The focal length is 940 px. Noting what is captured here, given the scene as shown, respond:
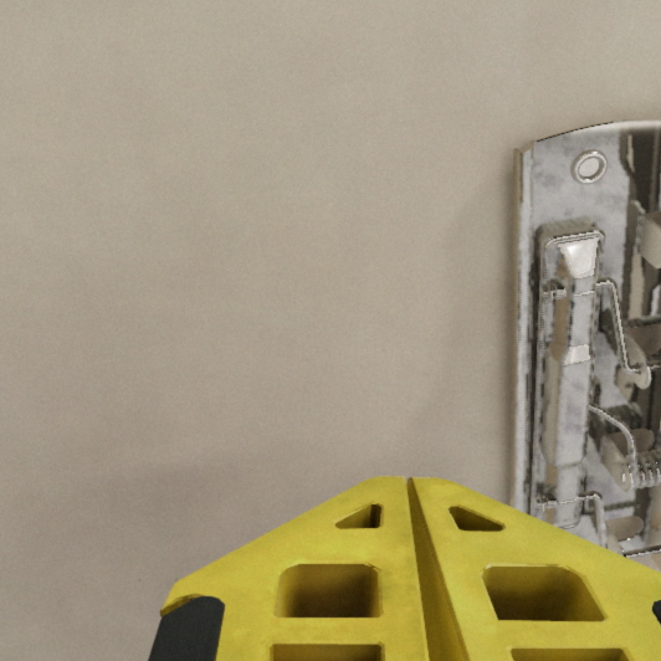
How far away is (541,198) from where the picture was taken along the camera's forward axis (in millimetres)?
147

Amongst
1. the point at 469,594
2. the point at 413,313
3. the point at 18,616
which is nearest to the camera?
the point at 469,594

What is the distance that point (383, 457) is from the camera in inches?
6.83

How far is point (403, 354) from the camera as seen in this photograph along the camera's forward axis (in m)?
0.161

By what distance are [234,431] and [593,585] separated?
0.266ft

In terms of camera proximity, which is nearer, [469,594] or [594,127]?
[469,594]

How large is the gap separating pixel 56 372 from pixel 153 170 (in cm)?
3.8

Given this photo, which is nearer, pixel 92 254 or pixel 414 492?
pixel 414 492

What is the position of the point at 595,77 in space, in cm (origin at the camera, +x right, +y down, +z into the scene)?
(3.9, -3.7, 13.9)

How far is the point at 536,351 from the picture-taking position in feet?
0.539

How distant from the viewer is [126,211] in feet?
0.445

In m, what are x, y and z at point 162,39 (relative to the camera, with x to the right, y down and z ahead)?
(-0.022, -0.038, 0.123)

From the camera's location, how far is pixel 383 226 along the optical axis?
0.479 ft

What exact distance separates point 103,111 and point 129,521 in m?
0.078

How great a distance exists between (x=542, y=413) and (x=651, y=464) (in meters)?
0.023

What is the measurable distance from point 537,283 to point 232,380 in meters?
0.053

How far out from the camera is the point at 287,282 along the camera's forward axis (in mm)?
148

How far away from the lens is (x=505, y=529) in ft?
0.343

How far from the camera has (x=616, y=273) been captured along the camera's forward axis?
0.517ft

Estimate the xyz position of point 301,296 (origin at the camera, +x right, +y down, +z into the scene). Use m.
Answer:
(-0.005, -0.005, 0.150)

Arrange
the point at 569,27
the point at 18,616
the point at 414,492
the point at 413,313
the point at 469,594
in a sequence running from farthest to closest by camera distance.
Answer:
the point at 18,616
the point at 413,313
the point at 569,27
the point at 414,492
the point at 469,594

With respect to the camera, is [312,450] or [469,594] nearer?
[469,594]

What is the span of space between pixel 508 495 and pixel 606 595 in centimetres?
9.4
